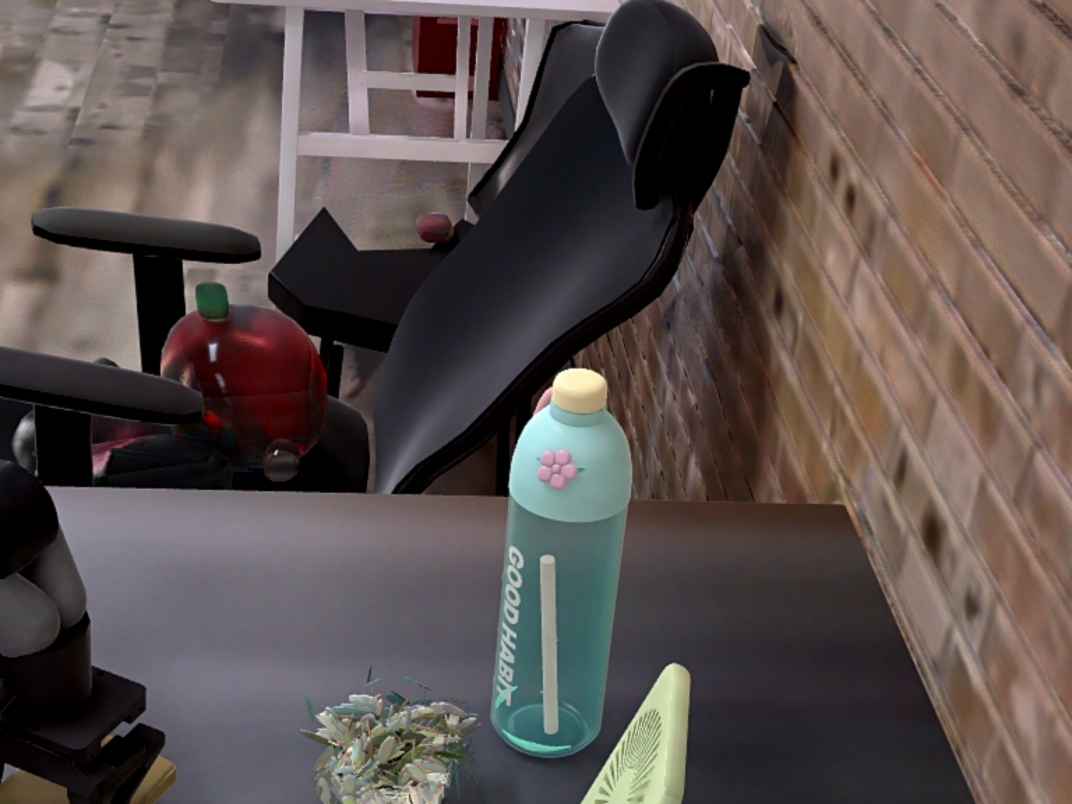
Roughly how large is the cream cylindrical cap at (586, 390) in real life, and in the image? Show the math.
Actual span ~ 3.4 cm
Opposite edges: (552, 390), (607, 390)
Span in pixels = 607 - 552 = 55 px
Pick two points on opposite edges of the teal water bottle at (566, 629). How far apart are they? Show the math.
Actual span ~ 7.5 cm
Opposite edges: (498, 622), (611, 634)
Span in pixels = sqrt((611 - 498)**2 + (634 - 622)**2) = 114 px
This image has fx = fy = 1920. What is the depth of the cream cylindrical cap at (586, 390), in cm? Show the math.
Distance = focal length * actual span / span in pixels = 1920 * 3.4 / 55 = 118.7 cm
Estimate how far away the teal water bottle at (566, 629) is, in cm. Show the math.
Distance = focal length * actual span / span in pixels = 1920 * 7.5 / 114 = 126.3 cm
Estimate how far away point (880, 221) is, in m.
1.581
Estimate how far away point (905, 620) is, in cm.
148.1
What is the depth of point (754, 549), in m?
1.553
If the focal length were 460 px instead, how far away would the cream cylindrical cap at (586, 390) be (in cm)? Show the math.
Distance = focal length * actual span / span in pixels = 460 * 3.4 / 55 = 28.4 cm
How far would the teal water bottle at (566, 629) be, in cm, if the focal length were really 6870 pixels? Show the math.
Distance = focal length * actual span / span in pixels = 6870 * 7.5 / 114 = 452.0 cm
